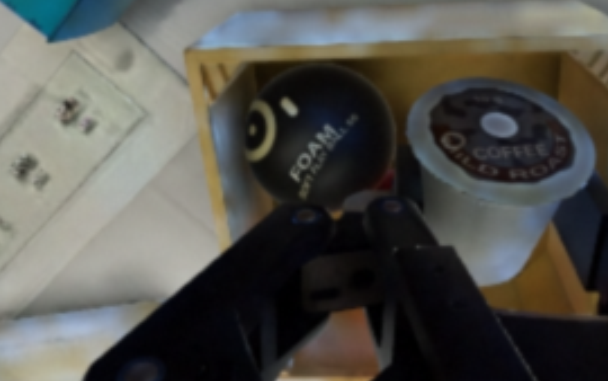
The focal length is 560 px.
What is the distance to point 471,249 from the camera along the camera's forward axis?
15.2 centimetres

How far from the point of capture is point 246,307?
0.097 m

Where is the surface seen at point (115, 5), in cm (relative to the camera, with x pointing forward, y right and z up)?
(21.2, -6.7, 6.9)

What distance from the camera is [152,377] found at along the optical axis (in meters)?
0.081

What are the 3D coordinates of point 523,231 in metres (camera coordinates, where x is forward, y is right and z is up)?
(0.143, 0.059, -0.010)

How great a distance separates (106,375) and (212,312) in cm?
1.7

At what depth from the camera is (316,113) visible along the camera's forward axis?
0.182 meters

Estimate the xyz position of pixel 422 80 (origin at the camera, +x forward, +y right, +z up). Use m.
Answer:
(0.218, 0.049, 0.045)

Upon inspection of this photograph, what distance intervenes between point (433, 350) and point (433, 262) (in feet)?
0.062

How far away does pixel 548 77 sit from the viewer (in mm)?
209

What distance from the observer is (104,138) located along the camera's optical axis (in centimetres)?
25.7

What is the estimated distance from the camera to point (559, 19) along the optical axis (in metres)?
0.165

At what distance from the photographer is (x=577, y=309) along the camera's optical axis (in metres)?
0.205

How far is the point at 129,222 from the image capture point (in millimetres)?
277
